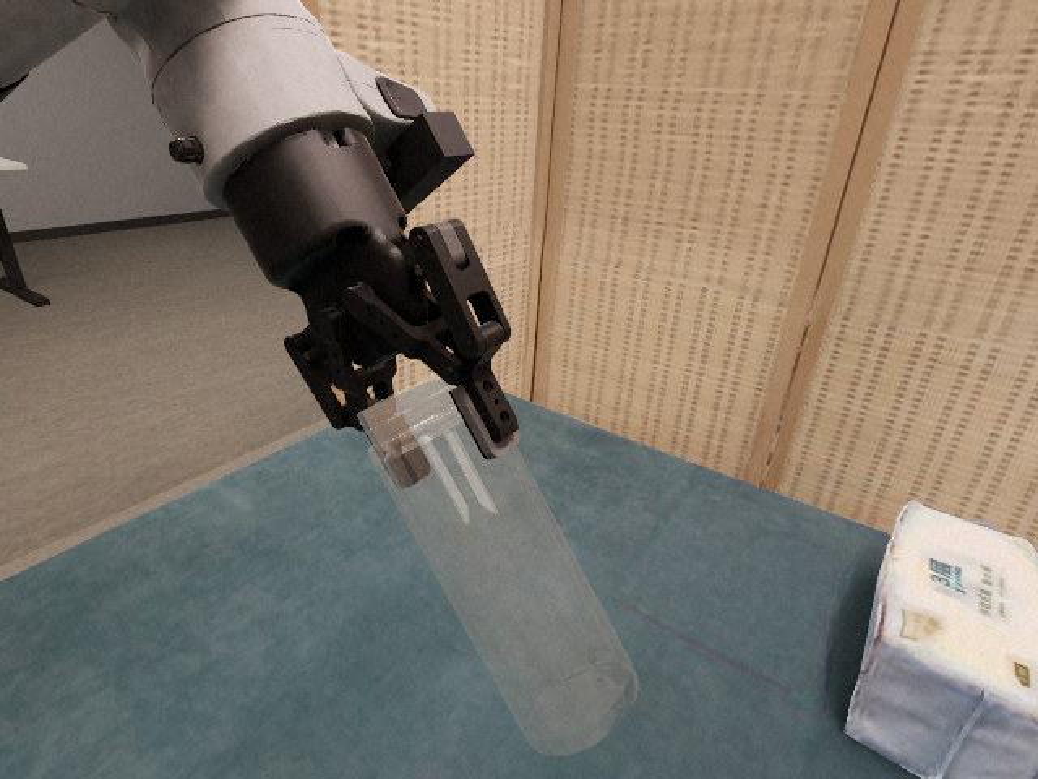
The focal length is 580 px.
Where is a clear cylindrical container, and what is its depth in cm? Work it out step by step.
Pixel: (550, 641)
Edge pixels: (407, 388), (603, 740)
Size in the image = sqrt((603 - 407)^2 + (740 - 388)^2) = 403 px
True size ≈ 18.9 cm
Depth = focal length * true size / size in the image = 580 * 18.9 / 403 = 27.2 cm
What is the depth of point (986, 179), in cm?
74.7
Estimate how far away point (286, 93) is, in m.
0.25
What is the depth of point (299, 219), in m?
0.25
